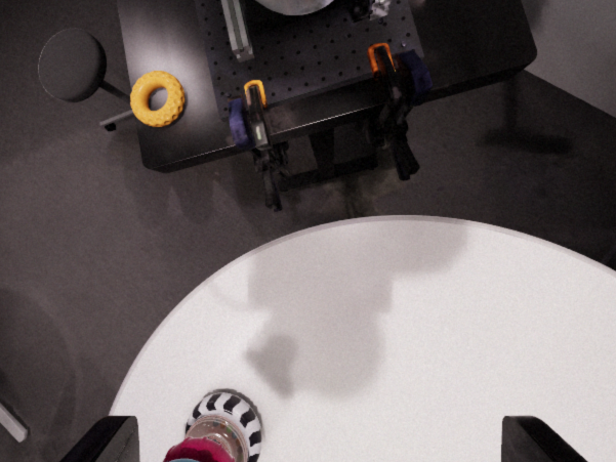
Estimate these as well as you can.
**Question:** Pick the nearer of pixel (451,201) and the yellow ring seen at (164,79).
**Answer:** The nearer one is the yellow ring seen at (164,79).

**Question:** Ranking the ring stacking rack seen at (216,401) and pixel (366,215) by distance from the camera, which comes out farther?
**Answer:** It would be pixel (366,215).

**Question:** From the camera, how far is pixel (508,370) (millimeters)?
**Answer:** Its depth is about 305 mm.

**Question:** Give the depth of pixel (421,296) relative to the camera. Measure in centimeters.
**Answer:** I'd estimate 31.2 cm.

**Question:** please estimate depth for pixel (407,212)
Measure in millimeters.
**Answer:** I'd say 1339 mm.

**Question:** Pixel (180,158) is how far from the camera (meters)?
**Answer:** 0.356 m from the camera.

